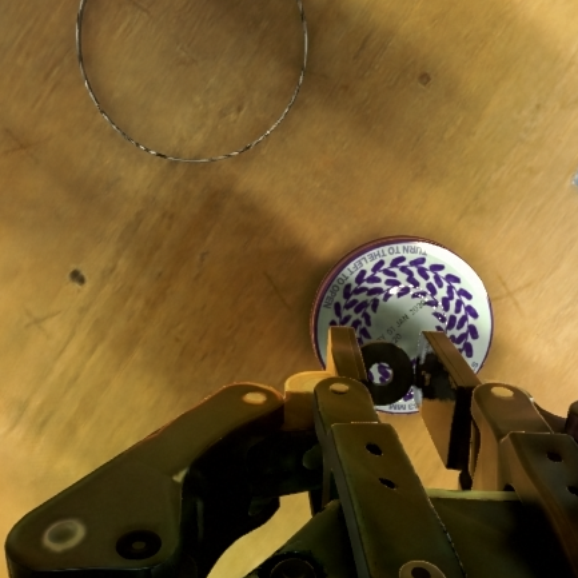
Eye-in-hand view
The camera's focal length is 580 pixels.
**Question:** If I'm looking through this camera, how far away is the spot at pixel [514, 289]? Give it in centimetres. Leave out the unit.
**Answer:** 21.4

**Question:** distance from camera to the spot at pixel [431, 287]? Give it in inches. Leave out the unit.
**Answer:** 8.1

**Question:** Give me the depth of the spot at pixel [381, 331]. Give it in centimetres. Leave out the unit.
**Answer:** 20.9

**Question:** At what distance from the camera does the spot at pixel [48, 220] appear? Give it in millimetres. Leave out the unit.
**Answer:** 209

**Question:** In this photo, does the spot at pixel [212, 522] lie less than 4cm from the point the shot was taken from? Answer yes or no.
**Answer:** No.

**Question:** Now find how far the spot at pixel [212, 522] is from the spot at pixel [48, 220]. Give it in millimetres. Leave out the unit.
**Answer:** 148

